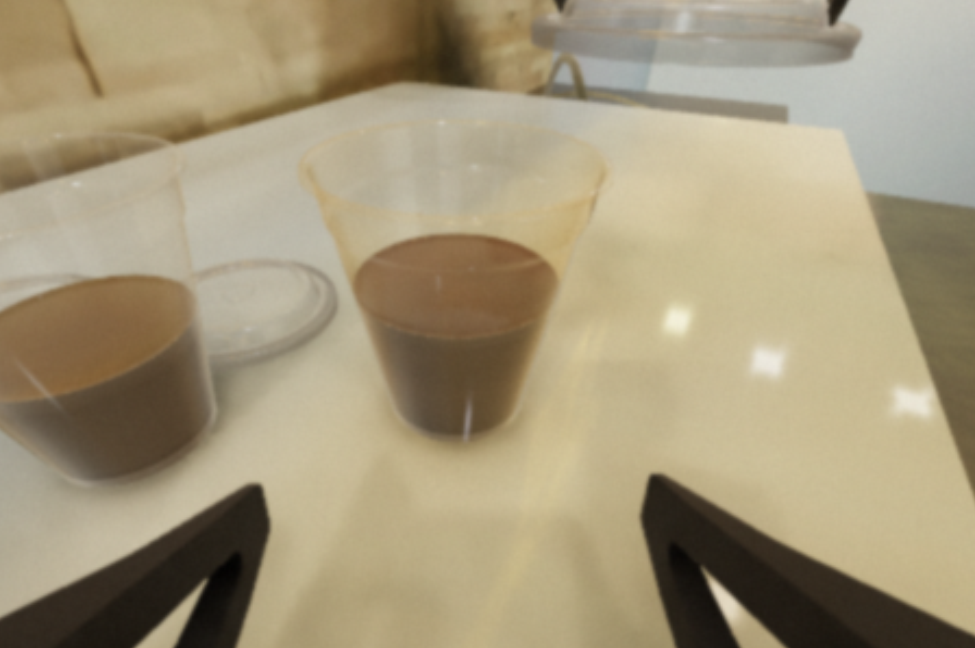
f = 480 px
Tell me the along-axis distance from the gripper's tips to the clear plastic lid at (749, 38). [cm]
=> About 4.8 centimetres along the axis.
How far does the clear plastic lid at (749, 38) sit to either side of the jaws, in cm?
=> Best guess: 6.9 centimetres right.
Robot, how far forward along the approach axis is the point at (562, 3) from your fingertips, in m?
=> About 0.102 metres, forward only.
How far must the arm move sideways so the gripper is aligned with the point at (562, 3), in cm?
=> 3.4 centimetres right.
